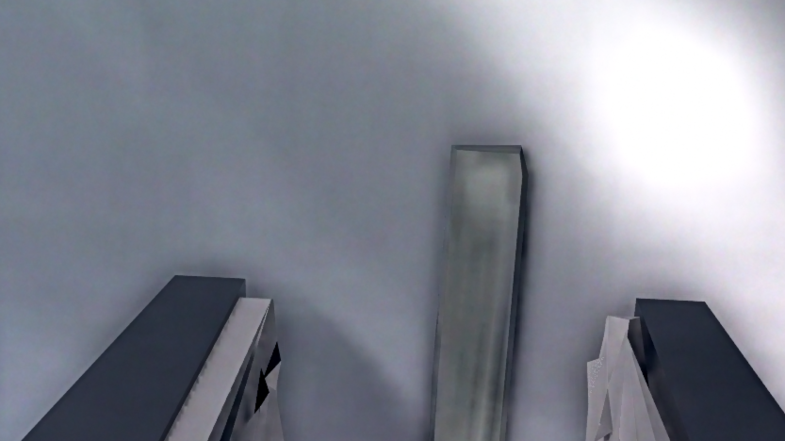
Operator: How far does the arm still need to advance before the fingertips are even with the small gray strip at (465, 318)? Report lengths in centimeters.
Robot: Approx. 0.8 centimeters
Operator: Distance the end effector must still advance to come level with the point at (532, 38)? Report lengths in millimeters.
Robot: Approx. 12 millimeters
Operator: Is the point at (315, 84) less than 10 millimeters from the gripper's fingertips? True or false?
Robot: False
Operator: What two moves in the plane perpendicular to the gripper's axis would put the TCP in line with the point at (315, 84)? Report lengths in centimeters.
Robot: 0.8 centimeters to the left / 1.9 centimeters up
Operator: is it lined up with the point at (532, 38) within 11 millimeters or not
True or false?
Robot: False
